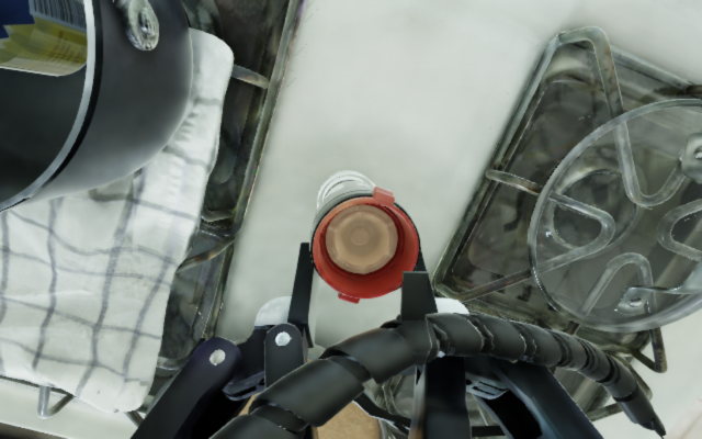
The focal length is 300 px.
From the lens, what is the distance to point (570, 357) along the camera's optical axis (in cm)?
9.3

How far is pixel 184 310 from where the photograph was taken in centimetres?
30.1

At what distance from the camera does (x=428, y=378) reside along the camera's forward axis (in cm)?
8.7

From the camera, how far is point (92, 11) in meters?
0.10

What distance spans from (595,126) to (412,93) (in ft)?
0.53

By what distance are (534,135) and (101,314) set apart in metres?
0.37

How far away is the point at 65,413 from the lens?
1.003ft

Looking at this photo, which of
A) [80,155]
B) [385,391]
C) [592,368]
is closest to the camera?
[592,368]

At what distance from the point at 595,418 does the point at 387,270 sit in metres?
0.29

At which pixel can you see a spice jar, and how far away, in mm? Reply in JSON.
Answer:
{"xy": [363, 228], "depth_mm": 129}

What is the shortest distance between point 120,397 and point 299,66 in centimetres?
27.3

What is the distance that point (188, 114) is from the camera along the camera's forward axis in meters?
0.19

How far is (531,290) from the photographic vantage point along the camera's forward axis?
0.963 feet

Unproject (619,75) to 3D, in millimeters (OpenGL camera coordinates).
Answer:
(193, 104, -219)

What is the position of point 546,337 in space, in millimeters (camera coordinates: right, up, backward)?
(56, -34, -88)

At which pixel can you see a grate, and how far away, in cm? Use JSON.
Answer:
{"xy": [593, 37], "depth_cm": 18.6}

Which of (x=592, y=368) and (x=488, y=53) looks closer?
(x=592, y=368)

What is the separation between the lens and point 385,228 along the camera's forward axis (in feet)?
0.40

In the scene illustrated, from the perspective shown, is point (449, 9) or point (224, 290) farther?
point (224, 290)
